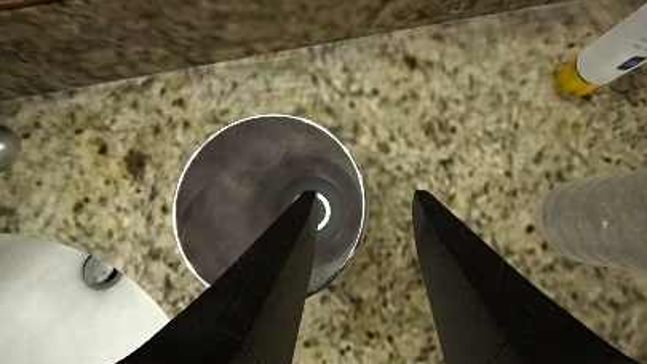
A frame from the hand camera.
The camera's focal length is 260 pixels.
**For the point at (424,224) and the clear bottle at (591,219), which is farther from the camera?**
clear bottle at (591,219)

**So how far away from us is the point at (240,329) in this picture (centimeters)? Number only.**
4.6

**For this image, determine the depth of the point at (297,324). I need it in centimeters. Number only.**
7.4

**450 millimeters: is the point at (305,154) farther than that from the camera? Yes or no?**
no

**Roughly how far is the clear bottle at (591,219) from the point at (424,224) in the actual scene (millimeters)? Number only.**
152

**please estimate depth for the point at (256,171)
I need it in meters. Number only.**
0.181

